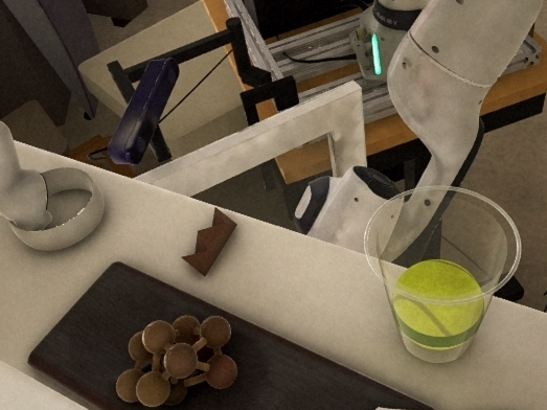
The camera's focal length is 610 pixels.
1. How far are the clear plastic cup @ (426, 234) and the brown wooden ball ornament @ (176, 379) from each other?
0.208 metres
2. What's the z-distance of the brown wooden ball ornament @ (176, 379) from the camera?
0.438 metres
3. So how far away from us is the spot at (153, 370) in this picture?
0.431 metres
